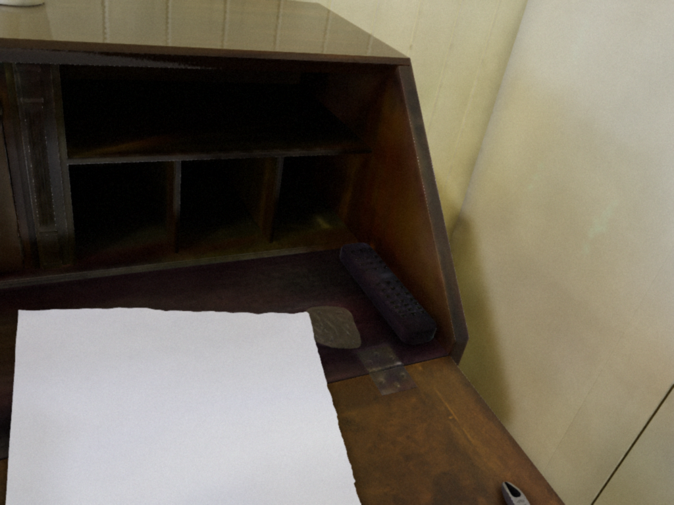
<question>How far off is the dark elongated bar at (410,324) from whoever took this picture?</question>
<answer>63.8 centimetres</answer>
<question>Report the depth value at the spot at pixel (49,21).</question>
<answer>55.6 centimetres</answer>
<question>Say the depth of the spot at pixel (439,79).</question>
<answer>107.7 centimetres</answer>
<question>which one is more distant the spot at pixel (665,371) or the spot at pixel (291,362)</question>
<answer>the spot at pixel (665,371)</answer>
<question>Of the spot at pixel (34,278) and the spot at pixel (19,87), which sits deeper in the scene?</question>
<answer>the spot at pixel (34,278)</answer>
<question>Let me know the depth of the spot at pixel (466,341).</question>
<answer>64.2 centimetres</answer>
